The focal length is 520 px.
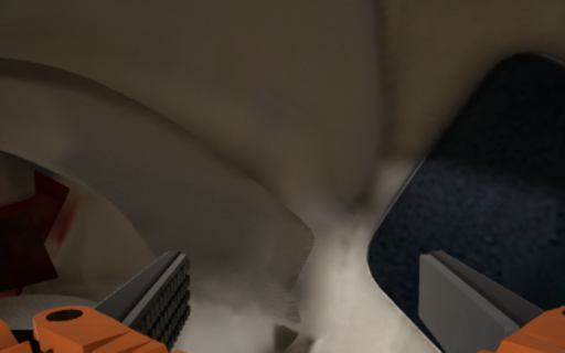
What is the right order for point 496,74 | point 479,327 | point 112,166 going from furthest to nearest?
point 496,74, point 112,166, point 479,327

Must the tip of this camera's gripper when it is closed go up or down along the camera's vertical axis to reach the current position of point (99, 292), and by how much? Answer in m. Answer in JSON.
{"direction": "down", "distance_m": 0.030}

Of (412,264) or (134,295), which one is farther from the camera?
(412,264)

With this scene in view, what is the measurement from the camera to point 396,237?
26.5 cm

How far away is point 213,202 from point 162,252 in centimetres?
3.2

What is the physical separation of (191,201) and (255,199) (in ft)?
0.098

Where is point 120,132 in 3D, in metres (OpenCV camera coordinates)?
(-0.074, -0.020, 0.237)

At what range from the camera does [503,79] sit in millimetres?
256

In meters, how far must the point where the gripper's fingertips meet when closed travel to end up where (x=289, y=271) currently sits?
0.067

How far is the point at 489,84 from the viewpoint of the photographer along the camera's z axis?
0.257 m

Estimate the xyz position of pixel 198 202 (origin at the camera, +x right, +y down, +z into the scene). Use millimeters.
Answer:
(-38, 12, 234)

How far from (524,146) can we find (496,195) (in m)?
0.028

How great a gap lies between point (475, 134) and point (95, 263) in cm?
21.0

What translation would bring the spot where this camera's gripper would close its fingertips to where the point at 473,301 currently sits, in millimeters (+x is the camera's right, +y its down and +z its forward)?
(36, -5, -58)

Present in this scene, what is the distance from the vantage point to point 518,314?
0.342 ft

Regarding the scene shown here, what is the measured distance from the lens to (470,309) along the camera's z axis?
0.388 ft

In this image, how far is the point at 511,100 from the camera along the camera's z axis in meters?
0.257

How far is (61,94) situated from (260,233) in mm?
113

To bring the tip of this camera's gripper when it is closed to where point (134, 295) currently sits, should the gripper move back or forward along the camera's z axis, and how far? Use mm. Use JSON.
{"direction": "back", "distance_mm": 57}

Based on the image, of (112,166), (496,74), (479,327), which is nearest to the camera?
(479,327)

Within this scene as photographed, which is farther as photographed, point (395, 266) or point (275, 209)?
point (395, 266)

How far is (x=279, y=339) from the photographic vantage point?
23.6cm

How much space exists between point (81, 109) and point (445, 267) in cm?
17.6

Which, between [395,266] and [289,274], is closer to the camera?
[289,274]

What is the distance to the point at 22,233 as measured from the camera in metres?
0.257

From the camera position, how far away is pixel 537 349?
7.6 centimetres

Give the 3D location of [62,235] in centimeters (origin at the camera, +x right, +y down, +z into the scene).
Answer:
(-11.9, 3.2, 28.0)
